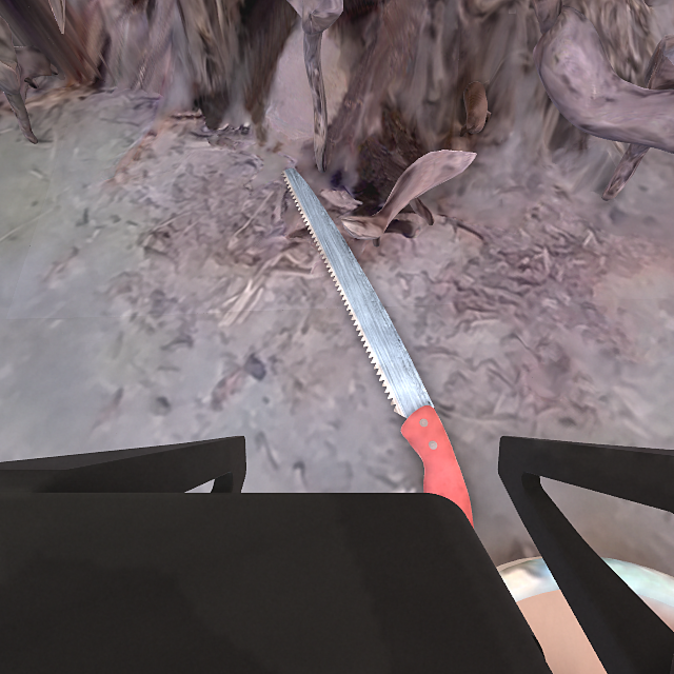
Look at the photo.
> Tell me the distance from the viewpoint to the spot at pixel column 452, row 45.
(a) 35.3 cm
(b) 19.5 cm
(a) 35.3 cm
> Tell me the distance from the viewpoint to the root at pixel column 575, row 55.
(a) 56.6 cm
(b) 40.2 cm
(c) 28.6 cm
(c) 28.6 cm
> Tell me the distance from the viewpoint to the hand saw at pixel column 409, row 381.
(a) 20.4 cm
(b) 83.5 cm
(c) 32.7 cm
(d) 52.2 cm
(c) 32.7 cm
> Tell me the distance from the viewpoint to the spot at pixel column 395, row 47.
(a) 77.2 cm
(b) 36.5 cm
(b) 36.5 cm
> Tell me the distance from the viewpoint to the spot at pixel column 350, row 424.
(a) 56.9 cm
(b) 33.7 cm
(b) 33.7 cm
